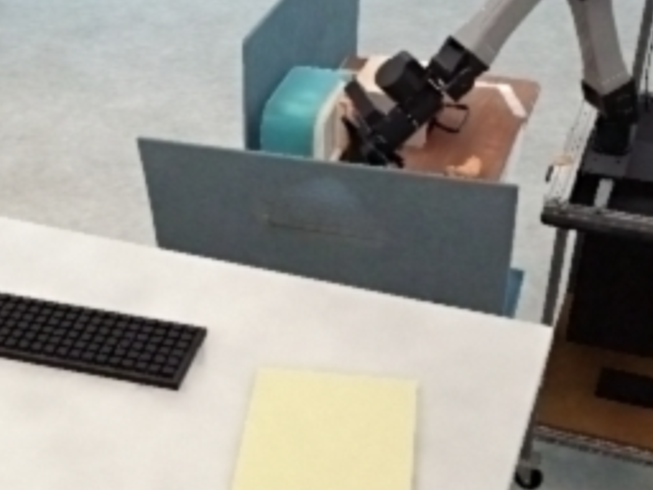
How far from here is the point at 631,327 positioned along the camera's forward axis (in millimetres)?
2575

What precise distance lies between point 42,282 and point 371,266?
569 mm

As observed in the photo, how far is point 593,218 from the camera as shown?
7.081ft

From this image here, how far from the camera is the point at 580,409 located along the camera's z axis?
247.4 centimetres

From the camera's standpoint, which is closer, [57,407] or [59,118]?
[57,407]

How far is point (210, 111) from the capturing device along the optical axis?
3.839 metres

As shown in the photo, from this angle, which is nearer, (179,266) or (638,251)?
(179,266)

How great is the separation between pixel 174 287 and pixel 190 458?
0.367m

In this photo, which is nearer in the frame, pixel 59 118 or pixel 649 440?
pixel 649 440

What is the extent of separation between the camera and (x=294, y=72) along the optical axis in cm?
221.9

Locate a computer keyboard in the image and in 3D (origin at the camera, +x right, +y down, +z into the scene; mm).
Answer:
(126,343), at (-271, 133, 1675)

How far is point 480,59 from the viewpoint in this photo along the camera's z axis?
2.019 metres

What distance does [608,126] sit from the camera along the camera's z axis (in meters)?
2.231

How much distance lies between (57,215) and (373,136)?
1.525 meters

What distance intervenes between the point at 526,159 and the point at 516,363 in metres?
1.990

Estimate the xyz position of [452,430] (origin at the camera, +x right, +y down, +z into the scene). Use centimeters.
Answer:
(15.7, 23.2, 158.2)

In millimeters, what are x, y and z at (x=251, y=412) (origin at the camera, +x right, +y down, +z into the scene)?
(-96, 213, 1585)

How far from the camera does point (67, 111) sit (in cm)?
382.5
